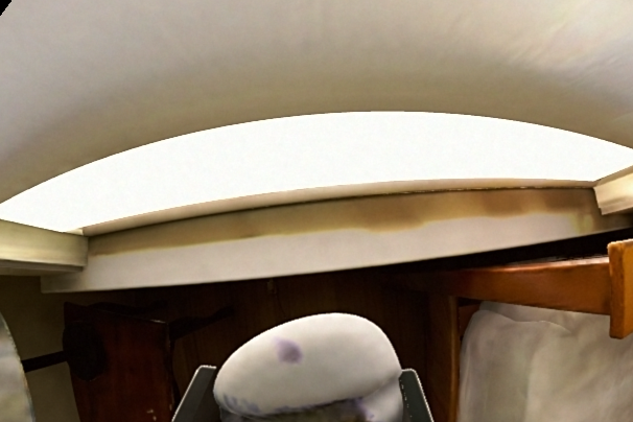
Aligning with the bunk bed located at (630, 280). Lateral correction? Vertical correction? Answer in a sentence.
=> To aim the arm at the bunk bed located at (630, 280), jog it 8.2 in to the right and 0.8 in up.
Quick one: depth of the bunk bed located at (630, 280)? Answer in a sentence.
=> The camera is separated from the bunk bed located at (630, 280) by 3.9 in.
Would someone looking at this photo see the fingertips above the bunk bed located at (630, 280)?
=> No.
